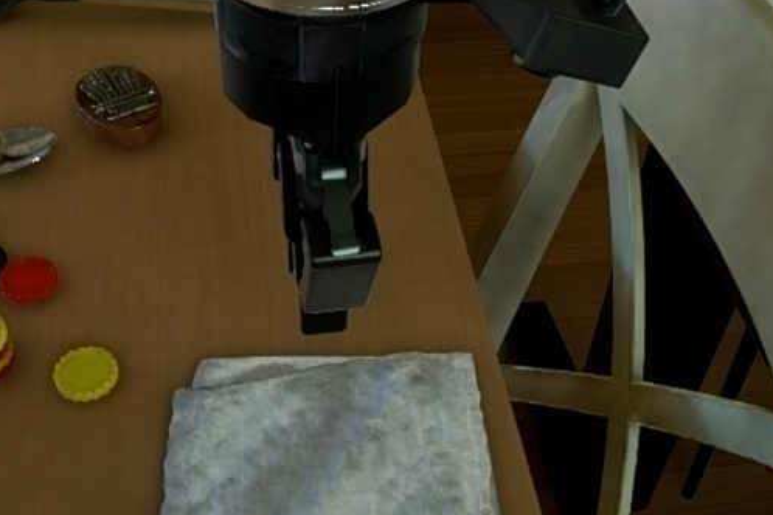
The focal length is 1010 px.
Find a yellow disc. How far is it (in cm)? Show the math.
Position in the image: (97, 371)
Endpoints: (54, 380), (117, 367)
Size in the image = √((117 − 54)² + (380 − 367)²) = 64 px
Physical size ≈ 3.2 cm
Distance = focal length × physical size ÷ size in the image = 1010 × 3.2 ÷ 64 = 50.5 cm
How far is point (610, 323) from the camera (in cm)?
103.1
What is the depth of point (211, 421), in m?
0.51
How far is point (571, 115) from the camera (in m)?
0.63
